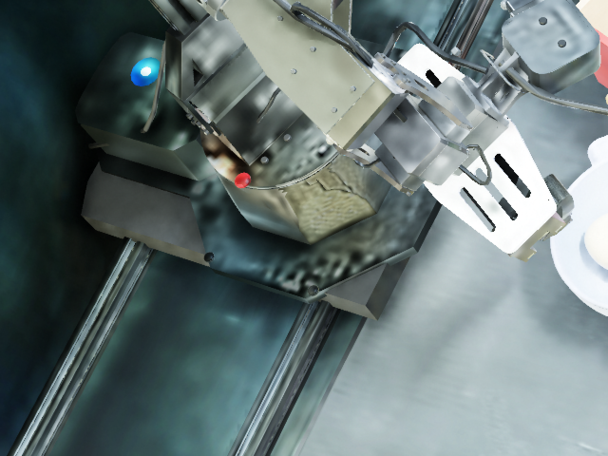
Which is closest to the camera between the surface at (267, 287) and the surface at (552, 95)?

the surface at (552, 95)

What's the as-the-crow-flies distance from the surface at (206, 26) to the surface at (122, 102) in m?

0.2 metres

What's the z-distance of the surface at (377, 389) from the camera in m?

1.7 metres

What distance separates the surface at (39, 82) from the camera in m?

1.7 metres

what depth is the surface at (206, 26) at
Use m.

1.6 metres

